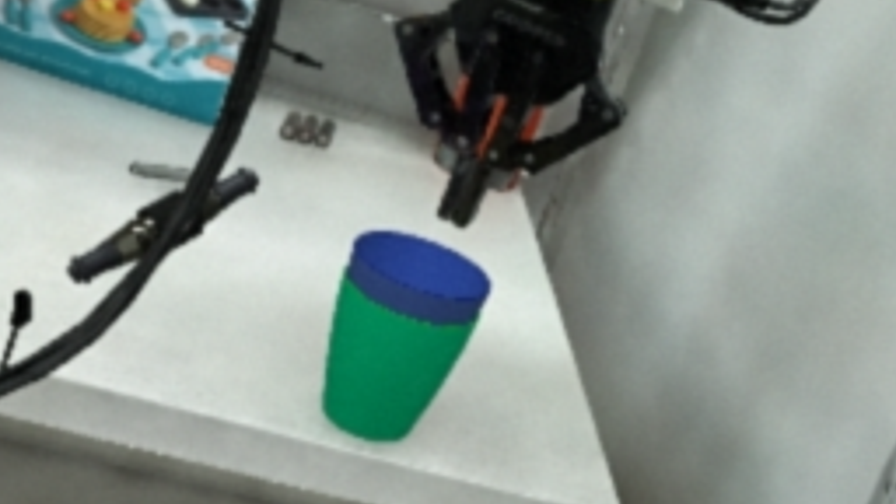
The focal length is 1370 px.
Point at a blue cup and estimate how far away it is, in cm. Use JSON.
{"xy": [418, 295], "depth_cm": 70.0}
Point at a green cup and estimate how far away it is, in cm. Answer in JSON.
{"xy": [383, 393], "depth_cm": 72.0}
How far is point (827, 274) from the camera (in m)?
0.784
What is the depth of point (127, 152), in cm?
100.0
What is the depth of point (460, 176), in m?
0.713
